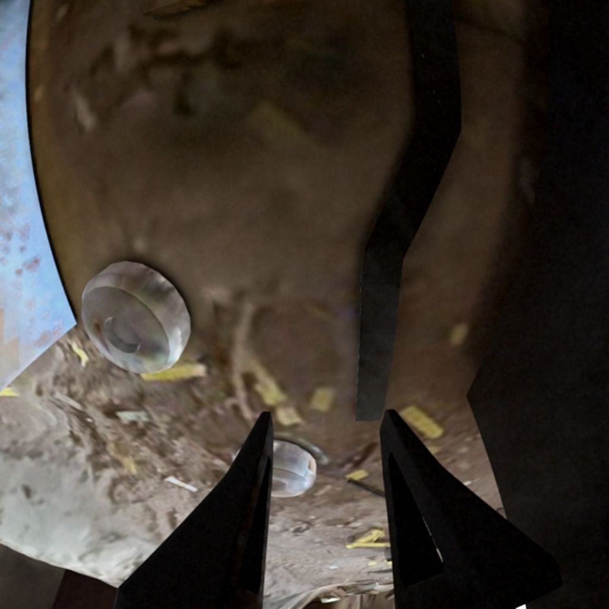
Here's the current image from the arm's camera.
Based on this wrist cam shot, is the long black strip @ <410, 187> left of where the TCP is now? Format: JSON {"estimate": false}
Would you say the spot at <529, 364> is left or right of the gripper? Format: JSON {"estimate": "right"}
Along the line the hand is pointing, how far ahead of the fingertips does the round translucent disc @ <140, 322> lie (m)? No need to be exact. Format: JSON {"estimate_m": 0.06}
